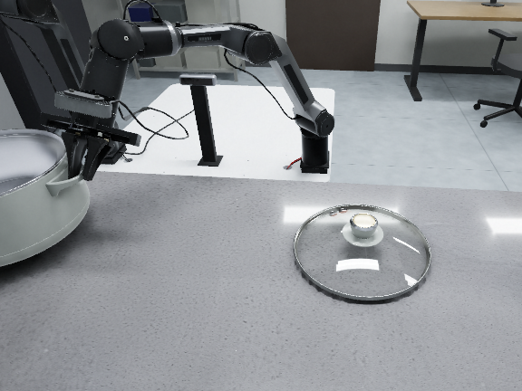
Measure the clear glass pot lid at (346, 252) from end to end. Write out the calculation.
Physical size ≈ 23.0 cm
Edges: (293, 252), (431, 252)
Size in pixels = 431 - 293 = 138 px
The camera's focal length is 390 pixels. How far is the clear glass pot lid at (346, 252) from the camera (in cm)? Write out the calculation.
Depth = focal length · physical size / size in pixels = 390 · 23.0 / 138 = 65.0 cm
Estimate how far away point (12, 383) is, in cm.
47.0
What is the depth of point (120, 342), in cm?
51.7
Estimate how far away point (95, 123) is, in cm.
58.8
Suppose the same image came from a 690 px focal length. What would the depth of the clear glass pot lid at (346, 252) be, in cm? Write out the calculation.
Depth = focal length · physical size / size in pixels = 690 · 23.0 / 138 = 115.0 cm
